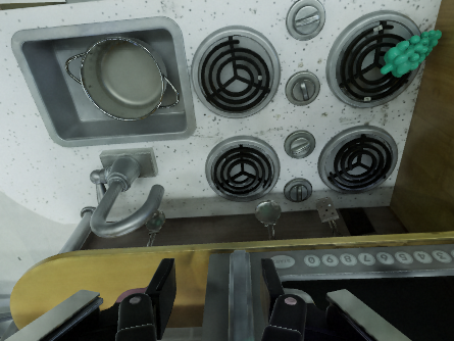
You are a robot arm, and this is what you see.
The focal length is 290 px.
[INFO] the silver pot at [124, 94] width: 13.4 cm
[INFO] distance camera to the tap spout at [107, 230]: 35.2 cm
